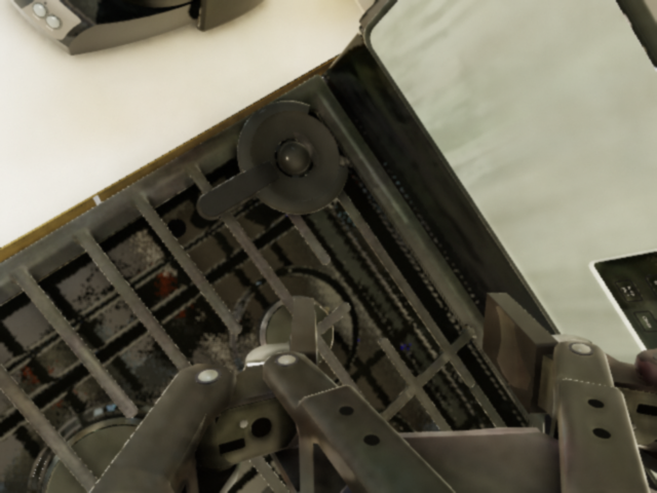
How far is the spot at pixel column 387, row 488 from where the picture was taken?
(a) 4 cm
(b) 13 cm
(c) 7 cm
Answer:
c
The spot at pixel column 195, row 23 — depth?
(a) 240 cm
(b) 46 cm
(c) 138 cm
(d) 79 cm
Answer:
b
The spot at pixel column 218, row 190 is less than 20 cm from camera, true?
(a) Yes
(b) No
Answer:
b
What's the distance from my viewpoint to the spot at pixel column 42, row 57?
(a) 82 cm
(b) 164 cm
(c) 41 cm
Answer:
c
